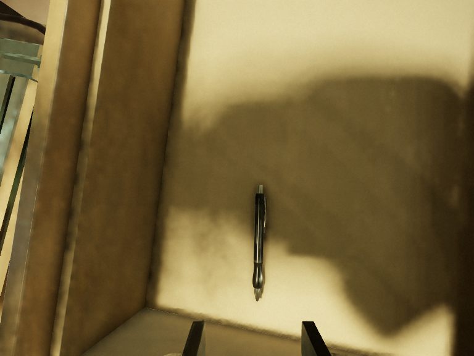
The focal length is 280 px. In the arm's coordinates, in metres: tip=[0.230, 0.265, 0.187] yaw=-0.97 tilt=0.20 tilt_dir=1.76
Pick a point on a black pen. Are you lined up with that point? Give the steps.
Black pen: at (258, 282)
Going straight down, the gripper lands at: (272, 261)
Offset right in the image ≈ -0.017 m
Offset up in the image ≈ -0.023 m
Image right, in the arm's axes = (cos(yaw), sin(yaw)) = (cos(-0.97), sin(-0.97)) = (0.565, -0.825)
Image up, in the arm's axes = (-sin(yaw), cos(yaw)) = (0.825, 0.565)
Move = offset right · image right + offset up · image up = -0.017 · (0.565, -0.825) + (-0.023) · (0.825, 0.565) = (-0.029, 0.001) m
Goal = tip + move = (0.230, 0.265) + (-0.029, 0.001) = (0.201, 0.266) m
Length of the move = √((-0.029)² + 0.001²) = 0.029 m
Lined up (within 0.02 m)? 0.029 ≥ 0.02, so no
